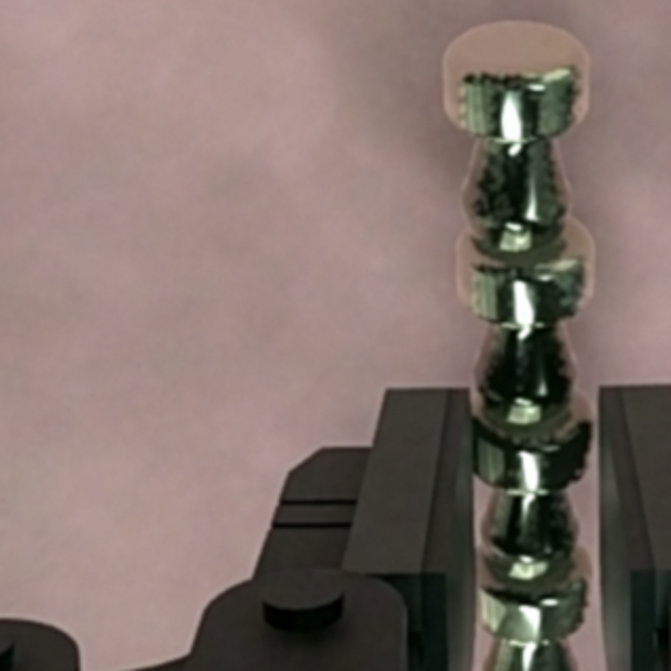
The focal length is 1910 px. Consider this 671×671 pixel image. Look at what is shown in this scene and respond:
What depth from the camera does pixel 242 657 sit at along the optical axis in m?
0.110

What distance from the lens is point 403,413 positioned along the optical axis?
0.483 ft

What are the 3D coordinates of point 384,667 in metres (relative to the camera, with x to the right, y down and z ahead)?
(0.003, 0.018, 0.108)

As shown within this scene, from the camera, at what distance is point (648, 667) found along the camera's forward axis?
122 mm

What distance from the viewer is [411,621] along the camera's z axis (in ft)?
0.401

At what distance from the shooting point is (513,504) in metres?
0.160

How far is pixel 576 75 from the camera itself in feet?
0.451

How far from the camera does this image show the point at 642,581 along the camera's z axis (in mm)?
120

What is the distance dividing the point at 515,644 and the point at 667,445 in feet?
0.120

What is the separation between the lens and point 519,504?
0.160 m

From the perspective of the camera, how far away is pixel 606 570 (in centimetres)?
14.9

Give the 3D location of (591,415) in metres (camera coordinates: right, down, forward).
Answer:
(0.021, 0.007, 0.157)

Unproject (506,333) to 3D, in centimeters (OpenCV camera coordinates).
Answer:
(1.4, 0.0, 15.1)

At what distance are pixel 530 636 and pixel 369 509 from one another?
39 mm

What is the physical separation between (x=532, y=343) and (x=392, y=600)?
0.132ft

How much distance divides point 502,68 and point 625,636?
4.1 cm
